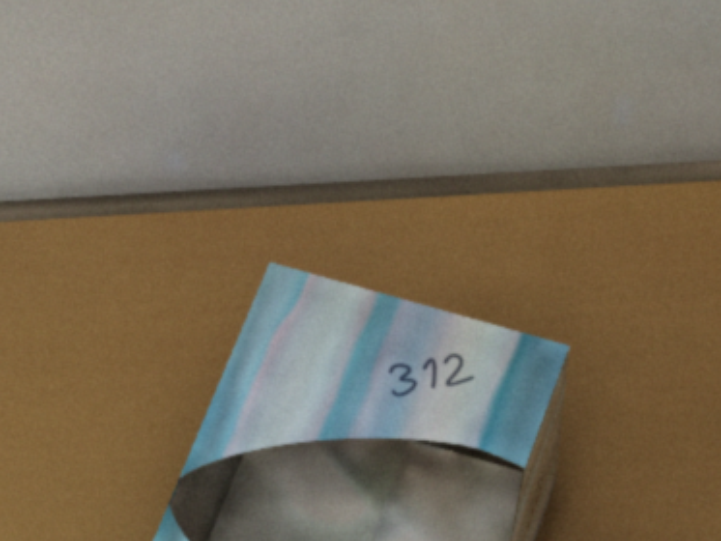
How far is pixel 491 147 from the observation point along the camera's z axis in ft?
5.772

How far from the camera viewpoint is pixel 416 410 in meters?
1.559

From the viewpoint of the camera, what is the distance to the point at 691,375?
168.6 centimetres

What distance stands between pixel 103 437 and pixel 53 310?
0.214 feet

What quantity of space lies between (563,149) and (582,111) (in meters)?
0.027

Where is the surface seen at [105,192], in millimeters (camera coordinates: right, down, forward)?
(-107, -33, 1761)

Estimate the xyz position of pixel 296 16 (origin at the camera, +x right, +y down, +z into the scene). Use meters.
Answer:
(-0.025, -0.101, 1.676)

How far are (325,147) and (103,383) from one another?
149 mm

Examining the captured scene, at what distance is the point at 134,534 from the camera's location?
5.372 ft

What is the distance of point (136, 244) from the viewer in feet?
5.635

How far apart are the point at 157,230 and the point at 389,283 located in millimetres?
98

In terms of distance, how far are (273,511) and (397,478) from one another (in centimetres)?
5.1

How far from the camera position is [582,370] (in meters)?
1.686

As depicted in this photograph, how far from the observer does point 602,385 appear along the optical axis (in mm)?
1682

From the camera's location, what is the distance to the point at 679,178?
1742mm

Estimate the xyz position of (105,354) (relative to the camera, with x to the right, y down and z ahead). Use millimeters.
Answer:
(-102, 34, 1686)

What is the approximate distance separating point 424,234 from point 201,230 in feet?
0.299

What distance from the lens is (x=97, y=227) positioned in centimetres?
172.2
